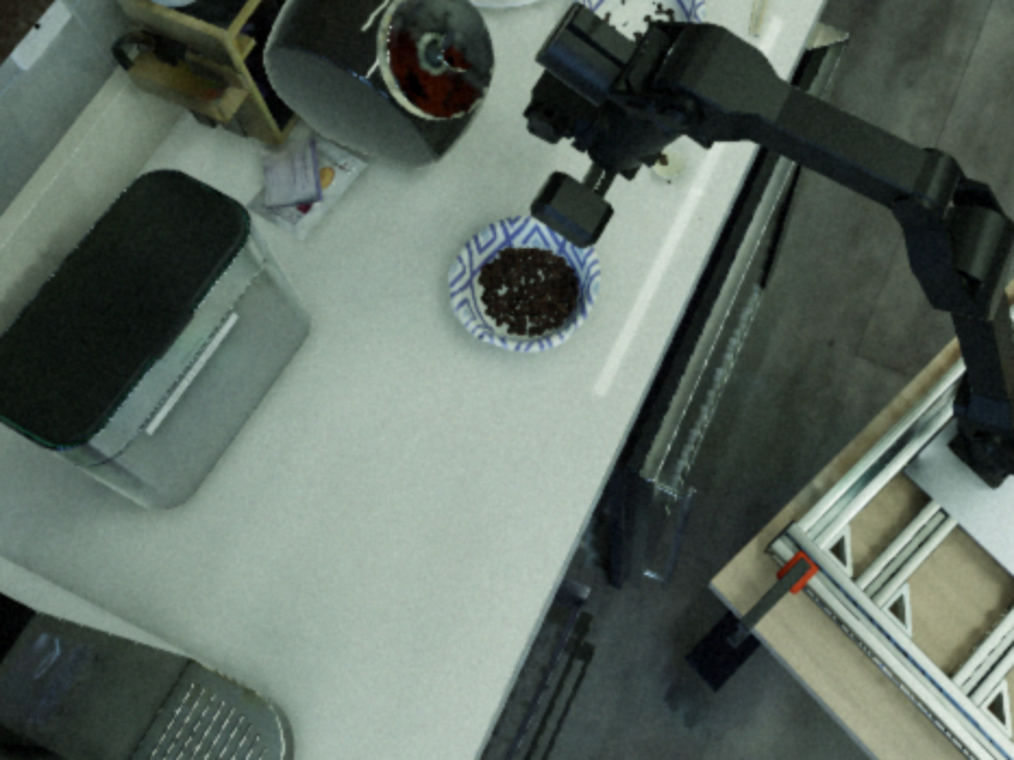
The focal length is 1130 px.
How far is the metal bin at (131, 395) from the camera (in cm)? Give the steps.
Real span: about 24.1 cm
Edges: (63, 459), (245, 208)
Span in pixels = sqrt((245 - 63)^2 + (459 - 208)^2) = 310 px
Distance = focal length * real span / span in pixels = 1130 * 24.1 / 310 = 87.8 cm
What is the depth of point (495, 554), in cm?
105.7
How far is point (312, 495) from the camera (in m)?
1.074
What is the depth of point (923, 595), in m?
1.148
